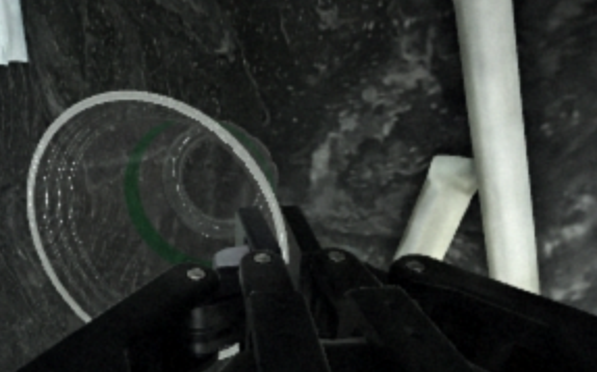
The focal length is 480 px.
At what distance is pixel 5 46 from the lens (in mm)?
254

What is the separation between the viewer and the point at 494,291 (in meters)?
0.121

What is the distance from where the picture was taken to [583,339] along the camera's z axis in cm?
10.6

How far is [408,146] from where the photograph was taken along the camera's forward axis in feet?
0.723

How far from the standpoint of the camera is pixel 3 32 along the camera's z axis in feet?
0.831

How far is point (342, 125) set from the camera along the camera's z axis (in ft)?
0.742

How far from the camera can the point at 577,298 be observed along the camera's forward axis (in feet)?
0.714

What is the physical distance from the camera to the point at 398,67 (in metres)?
0.213

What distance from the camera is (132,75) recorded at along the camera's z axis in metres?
0.252
